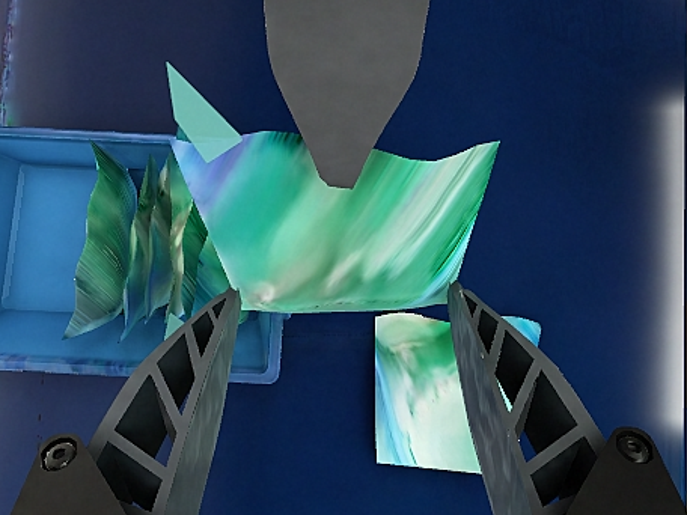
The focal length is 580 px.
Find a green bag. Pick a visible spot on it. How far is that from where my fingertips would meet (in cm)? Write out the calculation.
Where the fingertips would meet: pixel (344, 260), depth ≈ 15.8 cm
Green bag: pixel (314, 237), depth ≈ 13.7 cm
Ahead = object depth - fingertip depth = 13.7 - 15.8 = -2.1 cm
Right of the fingertips ≈ -0.7 cm
Down from the fingertips ≈ -0.7 cm
Distance = sqrt(ahead^2 + right^2 + down^2) = sqrt((-2.1)^2 + (-0.7)^2 + (-0.7)^2) = 2.3 cm
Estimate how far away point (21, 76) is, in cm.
29.0
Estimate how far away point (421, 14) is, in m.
0.090
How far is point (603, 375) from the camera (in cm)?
27.0
